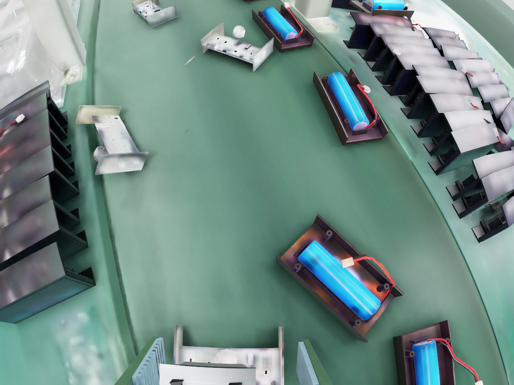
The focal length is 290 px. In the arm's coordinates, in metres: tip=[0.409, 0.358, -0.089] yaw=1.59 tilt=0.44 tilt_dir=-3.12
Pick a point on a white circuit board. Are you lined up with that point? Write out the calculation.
White circuit board: pixel (250, 50)
Where the gripper would land: (230, 356)
Error right in the image ≈ 0.016 m
Error up in the image ≈ 0.291 m
Image right, in the arm's axes = (cos(yaw), sin(yaw)) = (cos(1.59), sin(1.59)) = (-0.019, 1.000)
Image up, in the arm's axes = (-sin(yaw), cos(yaw)) = (-1.000, -0.019)
Move = error right * image right + error up * image up = 0.016 * (-0.019, 1.000) + 0.291 * (-1.000, -0.019) = (-0.291, 0.010) m
Goal = tip + move = (0.409, 0.358) + (-0.291, 0.010) = (0.118, 0.368) m
Distance to move = sqrt((-0.291)^2 + 0.010^2) = 0.291 m
Lined up (within 0.02 m)? 0.291 >= 0.02, so no
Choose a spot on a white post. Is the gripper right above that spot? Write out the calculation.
White post: pixel (47, 12)
Where the gripper would land: (230, 356)
Error right in the image ≈ -0.192 m
Error up in the image ≈ 0.278 m
Image right, in the arm's axes = (cos(yaw), sin(yaw)) = (cos(1.59), sin(1.59)) = (-0.019, 1.000)
Image up, in the arm's axes = (-sin(yaw), cos(yaw)) = (-1.000, -0.019)
Move = error right * image right + error up * image up = -0.192 * (-0.019, 1.000) + 0.278 * (-1.000, -0.019) = (-0.274, -0.197) m
Goal = tip + move = (0.409, 0.358) + (-0.274, -0.197) = (0.135, 0.161) m
Distance to move = sqrt((-0.274)^2 + (-0.197)^2) = 0.337 m
Lined up (within 0.02 m)? 0.337 >= 0.02, so no
